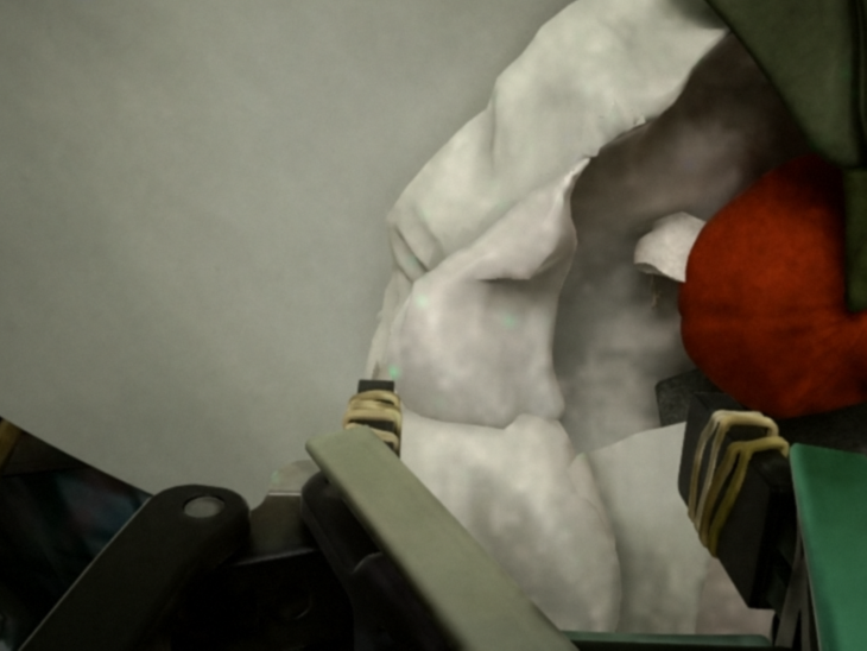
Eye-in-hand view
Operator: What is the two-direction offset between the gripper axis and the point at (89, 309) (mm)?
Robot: 151 mm left; 36 mm down
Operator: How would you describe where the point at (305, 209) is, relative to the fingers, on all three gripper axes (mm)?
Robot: 59 mm left; 12 mm up; 145 mm forward
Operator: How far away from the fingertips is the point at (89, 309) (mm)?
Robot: 238 mm
